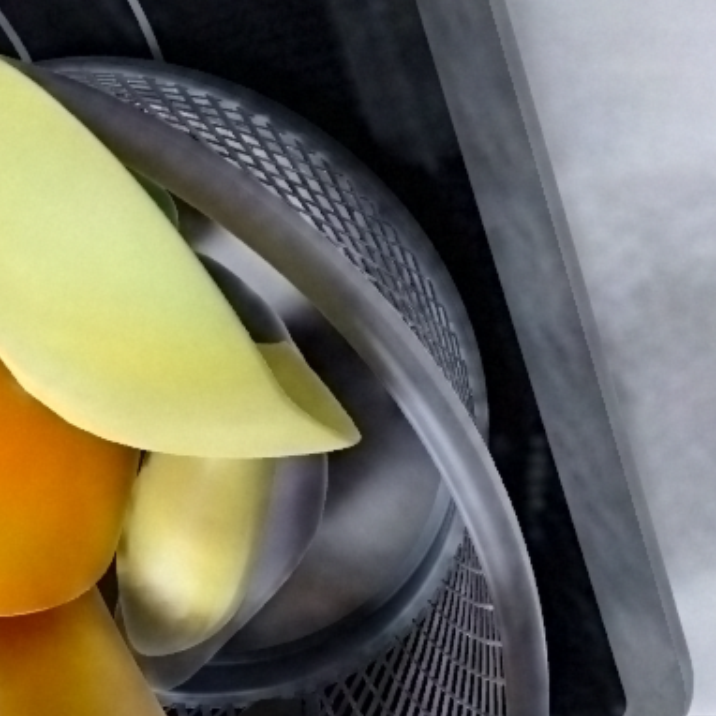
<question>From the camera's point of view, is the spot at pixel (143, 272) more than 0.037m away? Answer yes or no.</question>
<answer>Yes.</answer>
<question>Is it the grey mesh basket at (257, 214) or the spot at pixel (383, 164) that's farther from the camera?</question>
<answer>The spot at pixel (383, 164).</answer>
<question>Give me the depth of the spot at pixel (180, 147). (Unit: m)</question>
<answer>Around 0.097m.</answer>
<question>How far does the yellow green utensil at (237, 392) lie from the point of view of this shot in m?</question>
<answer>Around 0.077m.</answer>
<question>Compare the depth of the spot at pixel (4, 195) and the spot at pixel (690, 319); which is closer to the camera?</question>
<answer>The spot at pixel (4, 195).</answer>
